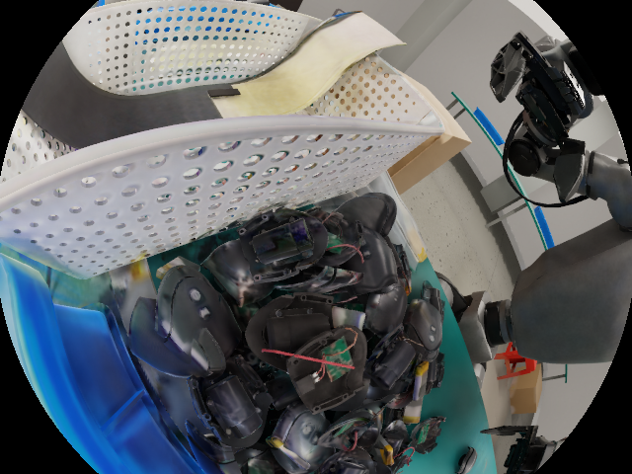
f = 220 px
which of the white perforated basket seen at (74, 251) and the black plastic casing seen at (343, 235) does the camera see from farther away The black plastic casing
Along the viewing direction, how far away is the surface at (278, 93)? Around 25.0 cm
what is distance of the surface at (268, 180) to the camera Around 11.3 cm
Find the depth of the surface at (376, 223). Around 19.9 cm
